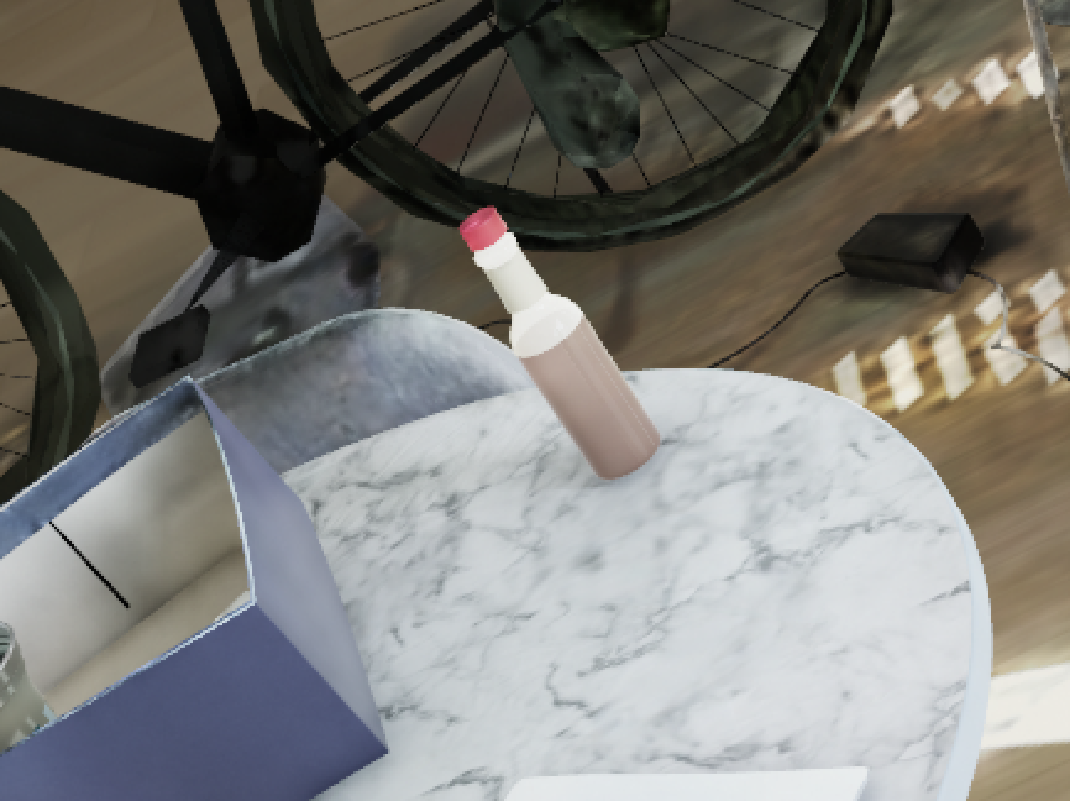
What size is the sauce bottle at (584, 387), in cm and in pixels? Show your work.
True size ~ 15.8 cm
Endpoints: (491, 247), (639, 469)
Apparent size = sqrt((639 - 491)**2 + (469 - 247)**2) = 267 px
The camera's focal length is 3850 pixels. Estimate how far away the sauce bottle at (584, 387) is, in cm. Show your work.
Distance from the camera = focal length * true size / apparent size = 3850 * 15.8 / 267 = 227.8 cm
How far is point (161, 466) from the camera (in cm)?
232.3
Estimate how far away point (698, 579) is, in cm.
205.5
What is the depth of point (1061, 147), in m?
3.724
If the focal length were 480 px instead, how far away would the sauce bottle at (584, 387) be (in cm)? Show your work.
Distance from the camera = focal length * true size / apparent size = 480 * 15.8 / 267 = 28.4 cm
